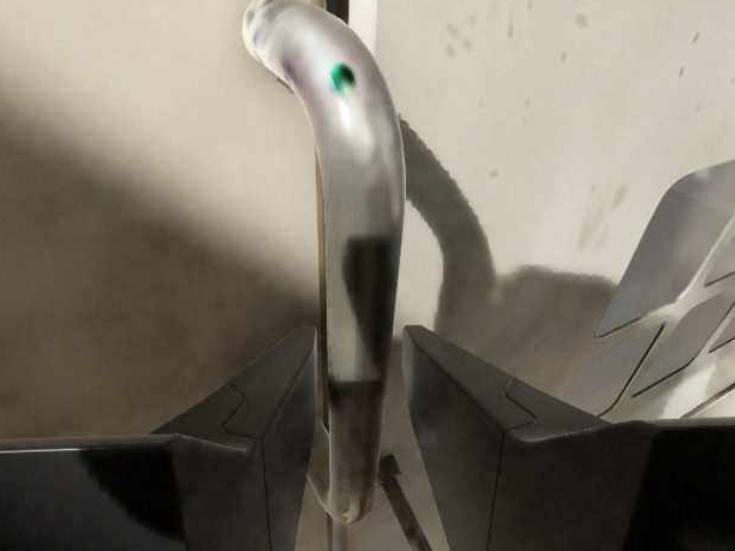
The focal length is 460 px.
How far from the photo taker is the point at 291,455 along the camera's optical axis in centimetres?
7.2

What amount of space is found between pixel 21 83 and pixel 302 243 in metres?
0.058

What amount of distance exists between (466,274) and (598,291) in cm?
9.1

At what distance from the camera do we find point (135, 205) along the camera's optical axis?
8.4 centimetres

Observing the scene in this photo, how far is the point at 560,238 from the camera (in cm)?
16.3

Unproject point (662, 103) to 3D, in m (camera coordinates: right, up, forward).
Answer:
(0.094, 0.055, 0.148)

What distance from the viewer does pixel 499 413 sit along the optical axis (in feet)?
0.202

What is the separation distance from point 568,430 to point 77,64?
0.282 ft

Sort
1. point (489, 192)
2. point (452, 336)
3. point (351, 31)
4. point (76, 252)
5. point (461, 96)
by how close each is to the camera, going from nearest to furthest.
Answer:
point (351, 31)
point (76, 252)
point (461, 96)
point (489, 192)
point (452, 336)

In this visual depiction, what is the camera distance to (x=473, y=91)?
0.354 feet

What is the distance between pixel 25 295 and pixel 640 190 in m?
0.190

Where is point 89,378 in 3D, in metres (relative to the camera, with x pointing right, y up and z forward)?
(-0.061, -0.023, 0.100)

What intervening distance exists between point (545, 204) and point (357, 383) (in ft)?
0.317

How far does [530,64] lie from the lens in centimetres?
11.2

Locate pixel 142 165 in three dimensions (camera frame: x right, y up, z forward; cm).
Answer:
(-4.0, 2.0, 8.1)

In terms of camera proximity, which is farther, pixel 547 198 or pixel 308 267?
pixel 547 198

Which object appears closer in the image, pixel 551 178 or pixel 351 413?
pixel 351 413

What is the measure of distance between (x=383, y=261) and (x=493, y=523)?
0.127 feet

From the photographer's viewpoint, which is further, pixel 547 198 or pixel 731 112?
pixel 731 112

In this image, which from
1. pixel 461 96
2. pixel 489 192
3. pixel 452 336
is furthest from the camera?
pixel 452 336

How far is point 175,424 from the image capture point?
0.058 metres

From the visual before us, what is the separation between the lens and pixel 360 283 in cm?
6.9

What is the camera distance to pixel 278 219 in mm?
101
